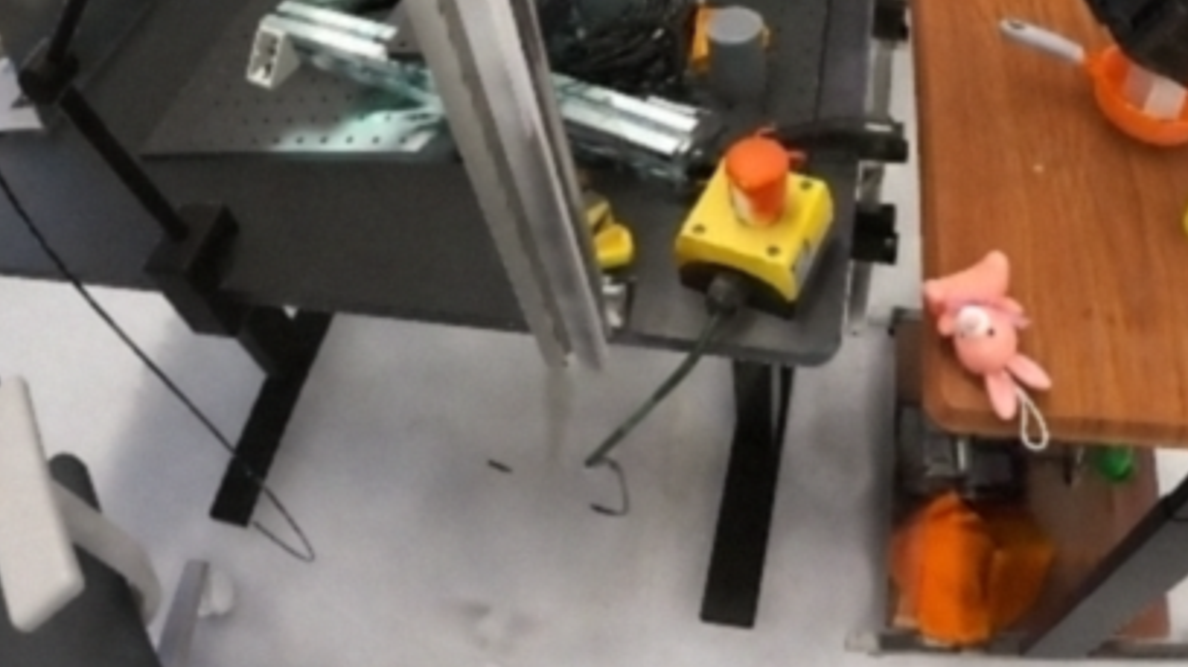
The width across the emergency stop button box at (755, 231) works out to 0.086 metres.
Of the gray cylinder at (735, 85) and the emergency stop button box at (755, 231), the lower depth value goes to the emergency stop button box.
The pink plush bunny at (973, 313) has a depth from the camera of 0.454 metres.
